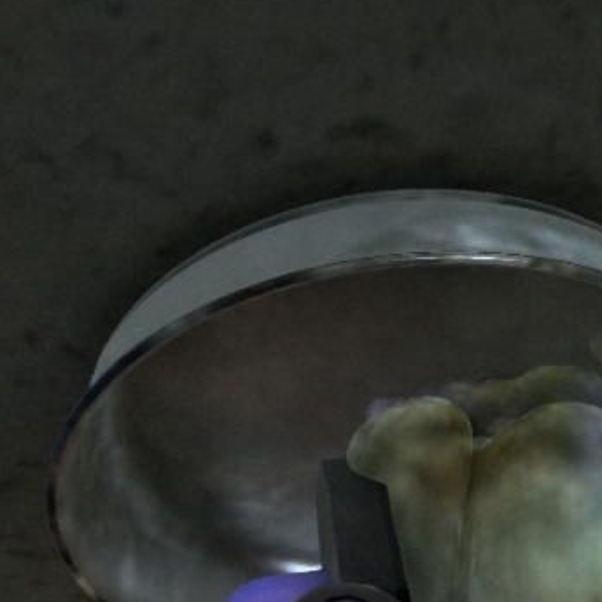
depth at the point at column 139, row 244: 0.229 m
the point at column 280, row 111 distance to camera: 0.210 m
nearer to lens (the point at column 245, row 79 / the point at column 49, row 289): the point at column 245, row 79
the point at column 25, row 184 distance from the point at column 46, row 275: 0.021 m
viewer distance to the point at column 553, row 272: 0.200 m
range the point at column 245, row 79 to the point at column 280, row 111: 0.008 m
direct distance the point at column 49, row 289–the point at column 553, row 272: 0.091 m
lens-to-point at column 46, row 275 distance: 0.233 m
